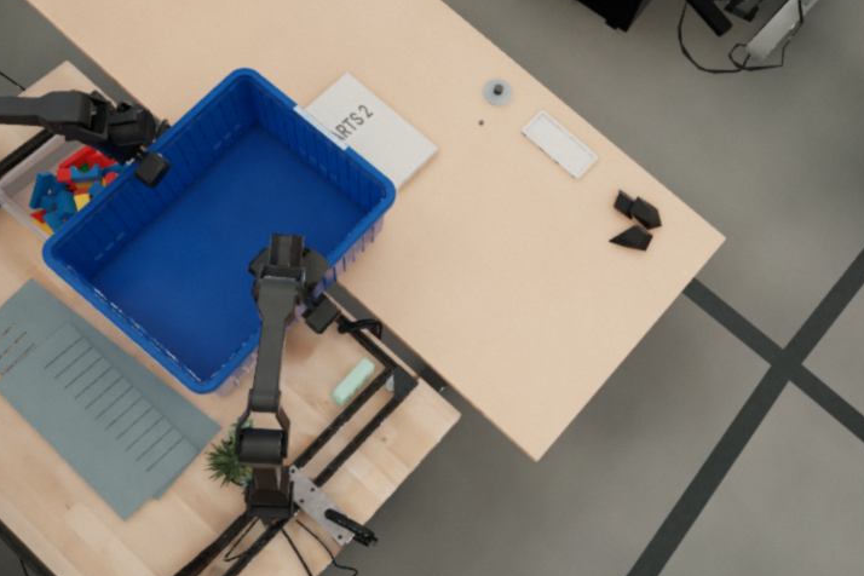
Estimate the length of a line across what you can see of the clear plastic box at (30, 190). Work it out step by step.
Real size ≈ 18.8 cm
Edges: (19, 220), (51, 138)
Size in the image = √((51 - 19)² + (220 - 138)²) = 88 px
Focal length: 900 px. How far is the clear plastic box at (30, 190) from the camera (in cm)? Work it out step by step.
Distance from the camera = focal length × real size / size in the image = 900 × 18.8 / 88 = 192.3 cm
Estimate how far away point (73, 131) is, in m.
1.55
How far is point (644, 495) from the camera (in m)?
2.73
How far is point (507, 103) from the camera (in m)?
2.23
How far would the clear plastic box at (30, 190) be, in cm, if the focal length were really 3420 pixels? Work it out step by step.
Distance from the camera = focal length × real size / size in the image = 3420 × 18.8 / 88 = 730.6 cm
